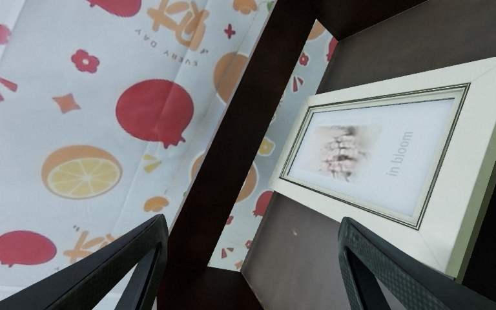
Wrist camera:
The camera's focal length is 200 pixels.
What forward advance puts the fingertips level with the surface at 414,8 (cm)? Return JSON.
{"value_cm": 20.9}
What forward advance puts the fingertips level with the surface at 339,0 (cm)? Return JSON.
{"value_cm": 24.9}
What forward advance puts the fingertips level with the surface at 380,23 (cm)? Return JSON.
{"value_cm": 24.1}
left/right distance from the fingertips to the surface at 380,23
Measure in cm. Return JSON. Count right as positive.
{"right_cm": 16.3}
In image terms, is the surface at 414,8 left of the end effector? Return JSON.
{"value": false}
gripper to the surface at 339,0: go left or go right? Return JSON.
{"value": "right"}
